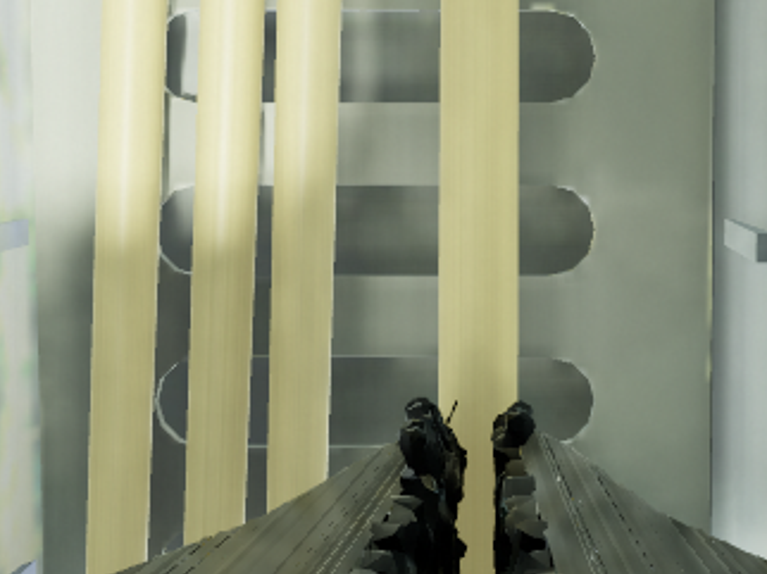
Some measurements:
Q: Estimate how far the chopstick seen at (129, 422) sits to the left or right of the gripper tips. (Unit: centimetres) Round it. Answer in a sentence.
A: I need to move sideways to line up with the chopstick seen at (129, 422), and the move is 4 centimetres left.
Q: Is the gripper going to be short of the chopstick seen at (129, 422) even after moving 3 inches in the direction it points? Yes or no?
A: no
